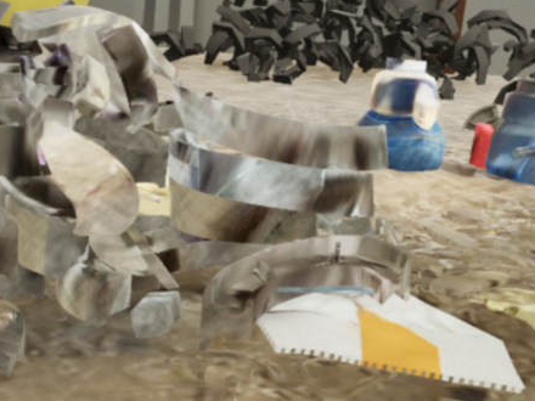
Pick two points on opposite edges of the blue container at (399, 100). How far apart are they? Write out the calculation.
Actual size ≈ 12.0 cm
Edges: (399, 58), (399, 171)
Size in the image = 171 − 58 = 113 px
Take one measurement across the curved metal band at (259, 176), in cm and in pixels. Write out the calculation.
Actual size ≈ 12.8 cm
Edges: (169, 155), (373, 203)
Size in the image = √((373 − 169)² + (203 − 155)²) = 210 px
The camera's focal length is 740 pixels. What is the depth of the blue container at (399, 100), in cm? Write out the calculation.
Depth = focal length × actual size ÷ size in the image = 740 × 12.0 ÷ 113 = 78.6 cm
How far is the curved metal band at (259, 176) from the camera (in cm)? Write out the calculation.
Depth = focal length × actual size ÷ size in the image = 740 × 12.8 ÷ 210 = 45.1 cm
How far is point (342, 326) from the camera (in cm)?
37.7
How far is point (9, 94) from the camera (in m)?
0.45
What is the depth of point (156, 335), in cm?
38.1
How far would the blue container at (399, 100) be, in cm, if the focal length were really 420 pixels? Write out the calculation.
Depth = focal length × actual size ÷ size in the image = 420 × 12.0 ÷ 113 = 44.6 cm
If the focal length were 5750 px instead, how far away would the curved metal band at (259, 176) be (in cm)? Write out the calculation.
Depth = focal length × actual size ÷ size in the image = 5750 × 12.8 ÷ 210 = 350.5 cm
